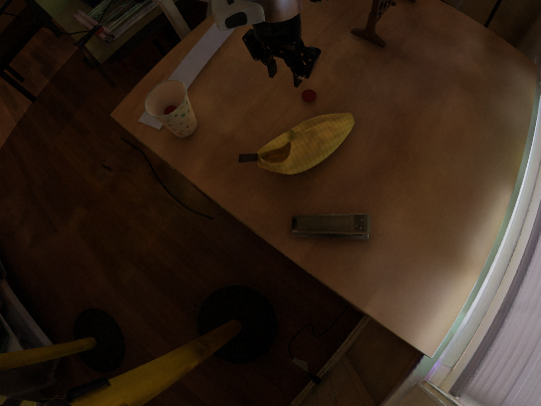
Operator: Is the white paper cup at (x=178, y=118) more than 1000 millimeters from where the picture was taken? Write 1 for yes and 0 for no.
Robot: 0
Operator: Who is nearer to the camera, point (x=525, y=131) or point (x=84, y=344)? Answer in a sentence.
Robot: The nearer to the camera, of point (x=525, y=131) and point (x=84, y=344), is point (x=525, y=131).
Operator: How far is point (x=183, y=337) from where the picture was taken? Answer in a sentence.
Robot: The image puts point (x=183, y=337) at a depth of 1187 millimeters.
